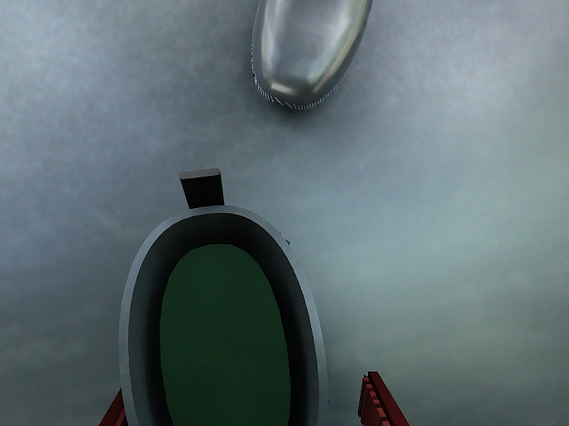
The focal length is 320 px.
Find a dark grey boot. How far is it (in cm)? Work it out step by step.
Position in the image: (292, 59)
Opposite edges: (251, 48), (358, 48)
Apparent span = 358 - 251 = 107 px
Physical span ~ 7.9 cm
Depth = focal length * physical span / apparent span = 320 * 7.9 / 107 = 23.6 cm
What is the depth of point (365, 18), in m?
0.235
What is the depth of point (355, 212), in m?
0.249
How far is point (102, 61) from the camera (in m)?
0.251
